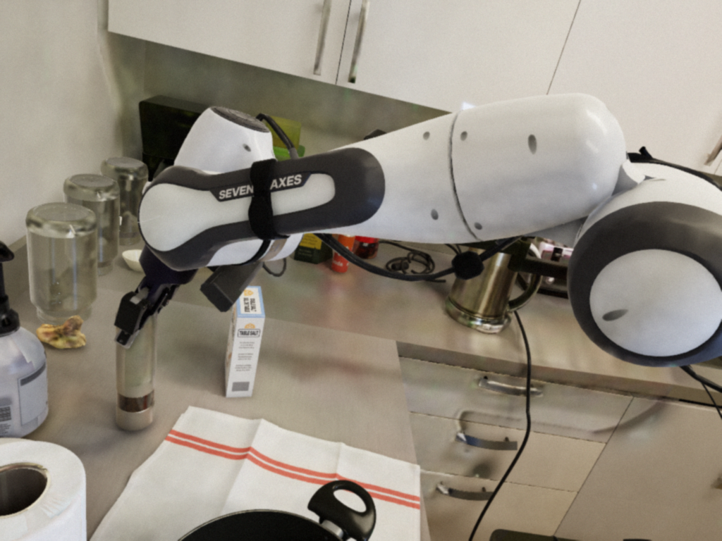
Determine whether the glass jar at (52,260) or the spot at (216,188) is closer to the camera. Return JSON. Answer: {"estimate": "spot at (216,188)"}
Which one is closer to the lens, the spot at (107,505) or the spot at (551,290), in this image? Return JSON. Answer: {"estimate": "spot at (107,505)"}
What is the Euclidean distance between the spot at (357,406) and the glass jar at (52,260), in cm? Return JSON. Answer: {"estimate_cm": 59.1}
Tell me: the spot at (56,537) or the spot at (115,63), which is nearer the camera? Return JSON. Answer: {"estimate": "spot at (56,537)"}
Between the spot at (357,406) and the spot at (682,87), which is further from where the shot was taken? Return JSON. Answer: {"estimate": "spot at (682,87)"}
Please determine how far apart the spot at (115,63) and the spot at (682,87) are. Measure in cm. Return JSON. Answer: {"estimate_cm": 139.4}
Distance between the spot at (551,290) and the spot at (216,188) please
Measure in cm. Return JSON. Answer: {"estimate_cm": 136.7}
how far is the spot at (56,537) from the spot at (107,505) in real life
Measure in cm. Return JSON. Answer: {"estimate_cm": 36.0}
